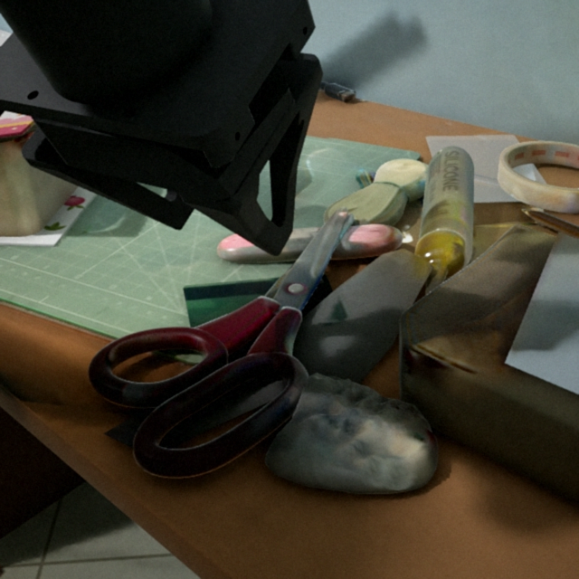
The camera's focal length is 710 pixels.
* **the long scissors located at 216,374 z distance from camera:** 312 millimetres
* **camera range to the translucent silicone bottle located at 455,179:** 445 millimetres
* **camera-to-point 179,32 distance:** 206 millimetres
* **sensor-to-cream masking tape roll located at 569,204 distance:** 466 millimetres
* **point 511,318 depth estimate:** 300 millimetres
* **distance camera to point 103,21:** 190 millimetres
